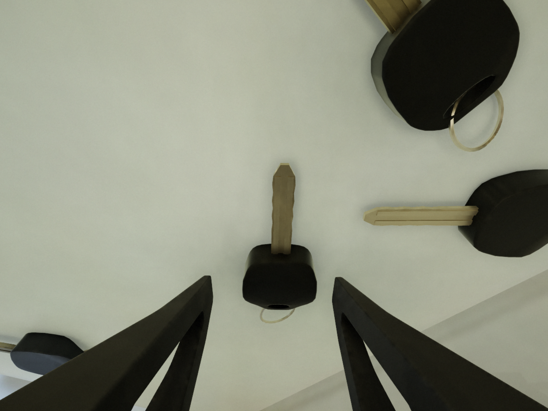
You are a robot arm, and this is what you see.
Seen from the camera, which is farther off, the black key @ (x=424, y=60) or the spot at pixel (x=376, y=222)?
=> The spot at pixel (x=376, y=222).
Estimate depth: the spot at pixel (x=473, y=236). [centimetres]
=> Around 9.3 centimetres.
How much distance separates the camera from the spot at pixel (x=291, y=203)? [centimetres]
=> Close to 8.9 centimetres.
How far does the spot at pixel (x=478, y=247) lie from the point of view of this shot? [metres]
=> Somewhere near 0.094 metres.
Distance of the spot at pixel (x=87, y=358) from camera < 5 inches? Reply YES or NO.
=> YES.
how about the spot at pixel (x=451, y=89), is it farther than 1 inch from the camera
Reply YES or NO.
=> YES.
